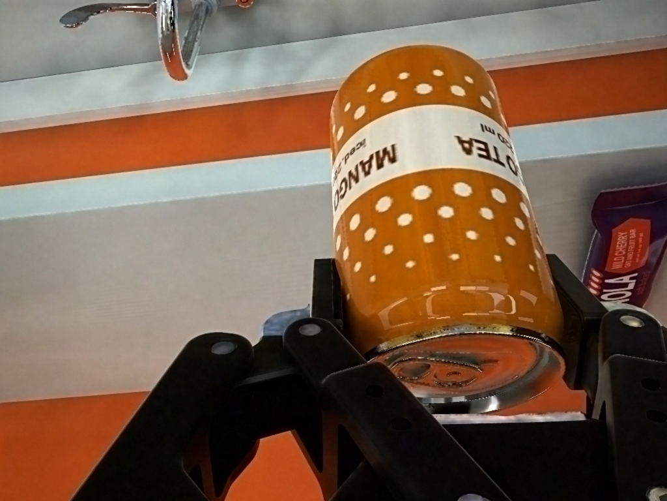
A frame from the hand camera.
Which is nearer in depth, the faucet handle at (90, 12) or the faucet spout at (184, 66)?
faucet spout

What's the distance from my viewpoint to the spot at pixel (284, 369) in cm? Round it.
12

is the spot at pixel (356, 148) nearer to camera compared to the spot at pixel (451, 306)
nope

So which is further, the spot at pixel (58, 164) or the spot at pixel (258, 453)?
spot at pixel (58, 164)

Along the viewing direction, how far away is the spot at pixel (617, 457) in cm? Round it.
8

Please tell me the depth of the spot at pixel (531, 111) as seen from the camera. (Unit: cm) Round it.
62

